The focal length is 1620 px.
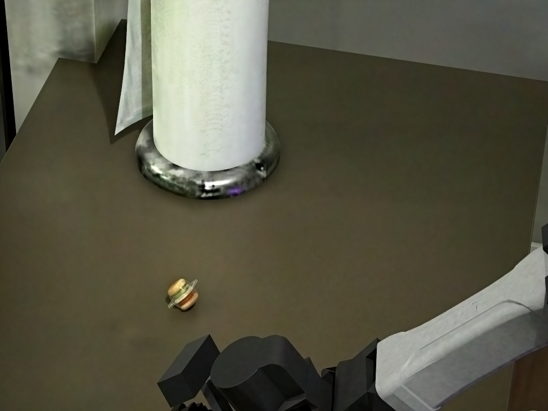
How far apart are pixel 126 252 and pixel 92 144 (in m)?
0.205

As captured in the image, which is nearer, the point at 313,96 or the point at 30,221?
the point at 30,221

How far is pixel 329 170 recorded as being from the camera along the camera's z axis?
1.982 metres

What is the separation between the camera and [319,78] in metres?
2.128

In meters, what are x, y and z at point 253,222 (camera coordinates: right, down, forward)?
(-0.024, 0.020, 1.904)

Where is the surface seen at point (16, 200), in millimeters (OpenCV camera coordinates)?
(-304, -5, 1921)

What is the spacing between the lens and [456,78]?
2136 mm

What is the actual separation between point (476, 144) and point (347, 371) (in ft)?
2.241

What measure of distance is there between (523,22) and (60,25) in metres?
0.959

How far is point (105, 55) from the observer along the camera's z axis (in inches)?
84.76

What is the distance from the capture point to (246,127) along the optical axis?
1.910 meters

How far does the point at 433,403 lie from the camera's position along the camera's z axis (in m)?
1.363

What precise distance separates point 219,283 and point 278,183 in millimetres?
191

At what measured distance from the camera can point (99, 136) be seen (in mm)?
2020

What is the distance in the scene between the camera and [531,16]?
9.021 ft

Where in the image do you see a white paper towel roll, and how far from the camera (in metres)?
(186,56), 1.828 metres

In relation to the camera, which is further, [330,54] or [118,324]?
[330,54]

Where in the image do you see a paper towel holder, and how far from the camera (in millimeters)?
(185,188), 1927 millimeters

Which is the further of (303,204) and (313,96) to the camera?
(313,96)
